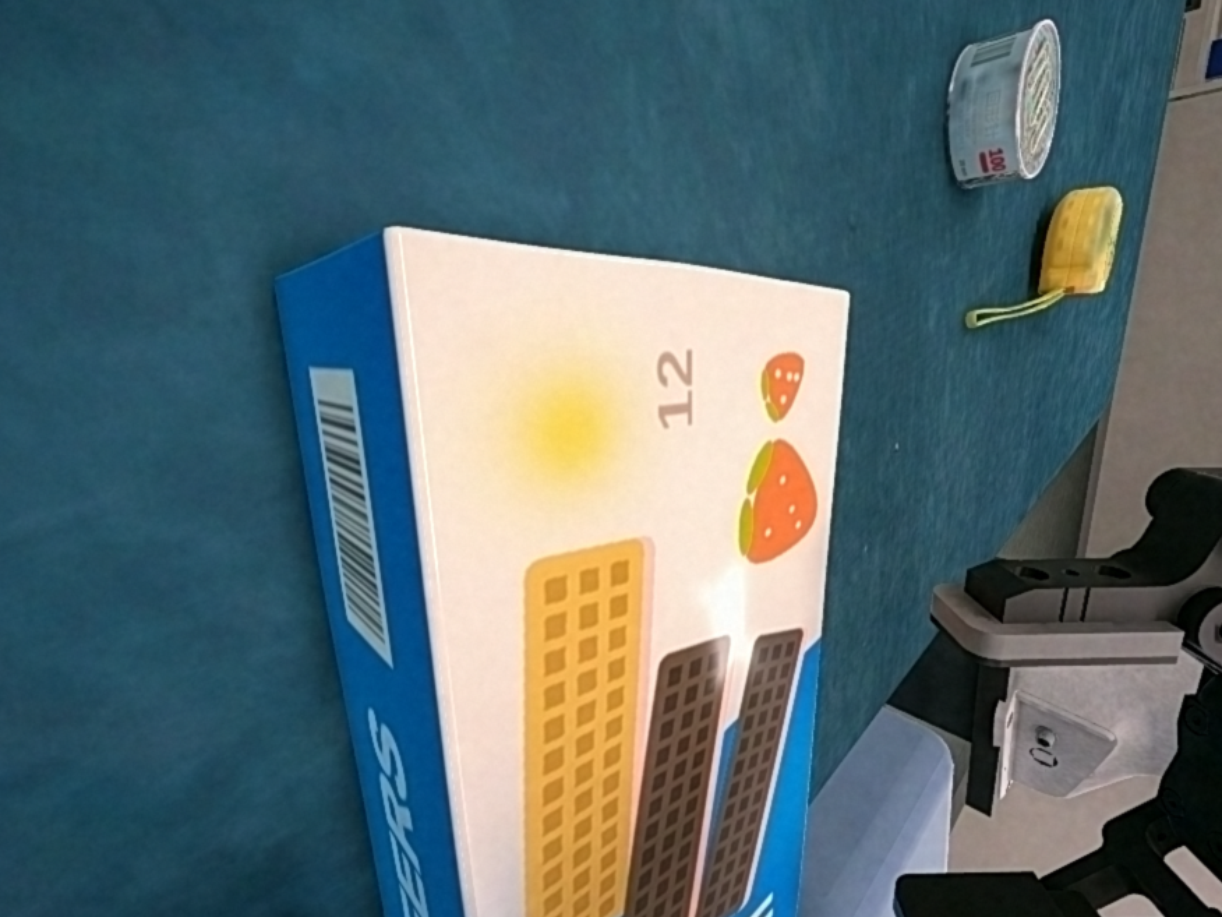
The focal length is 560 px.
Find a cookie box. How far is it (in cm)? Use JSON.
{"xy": [599, 642], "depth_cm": 8.6}
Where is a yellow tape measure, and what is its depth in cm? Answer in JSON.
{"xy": [1083, 217], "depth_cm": 35.6}
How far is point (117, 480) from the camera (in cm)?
8.2
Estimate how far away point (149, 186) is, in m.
0.08
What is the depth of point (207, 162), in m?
0.08
